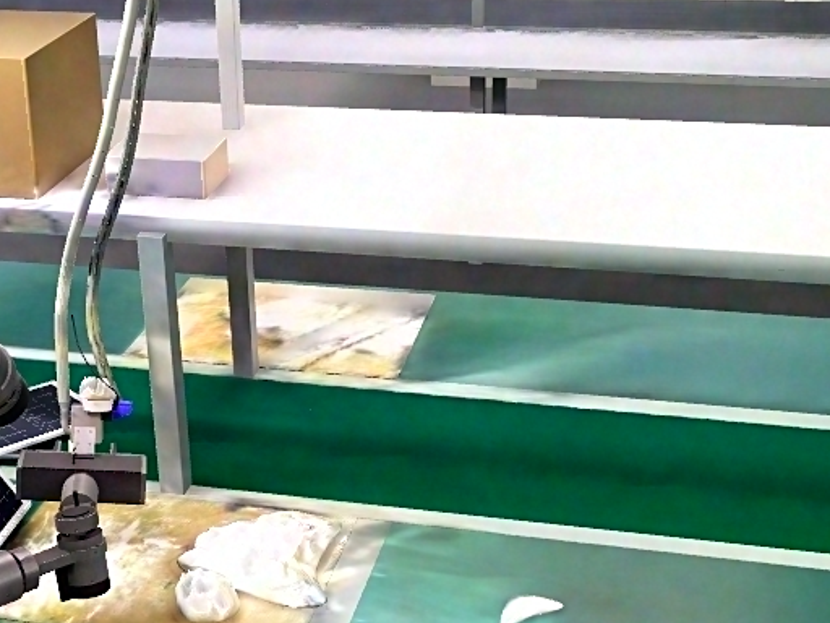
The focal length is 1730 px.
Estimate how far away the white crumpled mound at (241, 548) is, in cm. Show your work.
Real span ~ 17.9 cm
Endpoints: (196, 539), (318, 564)
Apparent span = sqrt((318 - 196)**2 + (564 - 539)**2) = 125 px
Distance from the camera = focal length * real span / apparent span = 1730 * 17.9 / 125 = 247.7 cm
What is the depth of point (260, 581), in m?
2.277
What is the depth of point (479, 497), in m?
2.484
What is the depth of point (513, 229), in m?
2.258
